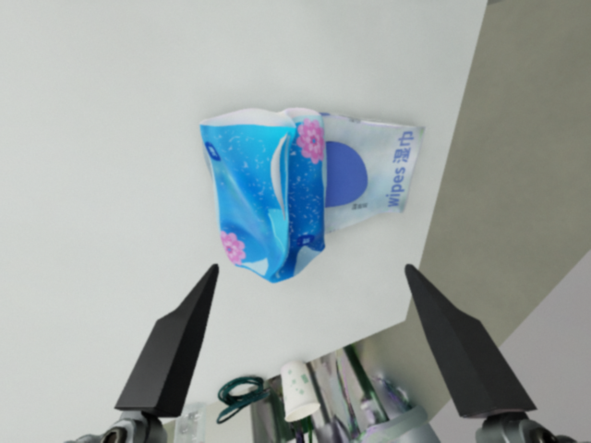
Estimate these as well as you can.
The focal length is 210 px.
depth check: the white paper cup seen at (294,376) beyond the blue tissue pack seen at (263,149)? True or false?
True
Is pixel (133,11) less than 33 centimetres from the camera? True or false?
True
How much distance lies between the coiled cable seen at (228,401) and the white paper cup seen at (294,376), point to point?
Around 16 centimetres
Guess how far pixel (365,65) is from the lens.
Around 19 centimetres
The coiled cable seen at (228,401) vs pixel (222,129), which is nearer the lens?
Pixel (222,129)
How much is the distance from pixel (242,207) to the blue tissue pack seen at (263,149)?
Around 5 centimetres
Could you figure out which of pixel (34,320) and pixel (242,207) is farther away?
Pixel (34,320)
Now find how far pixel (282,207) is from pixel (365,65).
Around 15 centimetres
